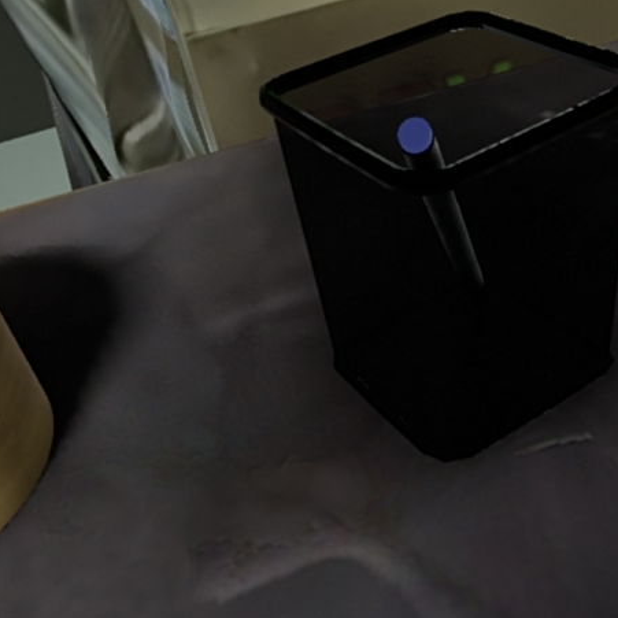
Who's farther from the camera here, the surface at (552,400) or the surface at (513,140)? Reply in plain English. Comparing the surface at (513,140) and the surface at (552,400), the more distant object is the surface at (552,400).
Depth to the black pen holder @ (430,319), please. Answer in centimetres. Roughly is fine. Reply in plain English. The black pen holder @ (430,319) appears at a camera distance of 20 centimetres.
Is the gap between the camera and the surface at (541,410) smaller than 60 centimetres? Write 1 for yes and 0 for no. 1
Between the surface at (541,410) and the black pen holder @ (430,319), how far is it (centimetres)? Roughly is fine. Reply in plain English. The estimated distance from the surface at (541,410) to the black pen holder @ (430,319) is 6 centimetres.
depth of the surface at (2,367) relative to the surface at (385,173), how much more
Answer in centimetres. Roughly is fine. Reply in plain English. Compared with the surface at (385,173), the surface at (2,367) is farther from the lens by 7 centimetres.
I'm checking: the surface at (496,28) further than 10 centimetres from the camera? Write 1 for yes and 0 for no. 1
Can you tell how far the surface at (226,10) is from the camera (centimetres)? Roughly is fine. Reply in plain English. The picture puts the surface at (226,10) at a depth of 44 centimetres.
